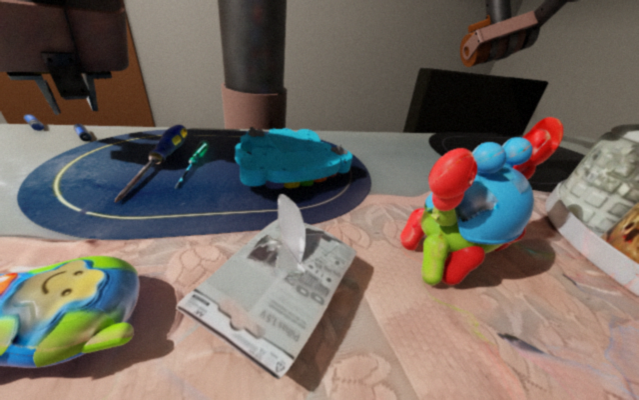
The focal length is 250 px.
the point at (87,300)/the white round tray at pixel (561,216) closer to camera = point at (87,300)
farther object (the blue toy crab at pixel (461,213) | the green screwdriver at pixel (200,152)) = green screwdriver
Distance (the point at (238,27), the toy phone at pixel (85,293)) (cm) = 59
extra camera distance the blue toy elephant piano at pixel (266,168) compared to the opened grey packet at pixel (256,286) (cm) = 13
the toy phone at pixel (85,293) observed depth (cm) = 15
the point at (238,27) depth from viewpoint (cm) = 55
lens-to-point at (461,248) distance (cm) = 22
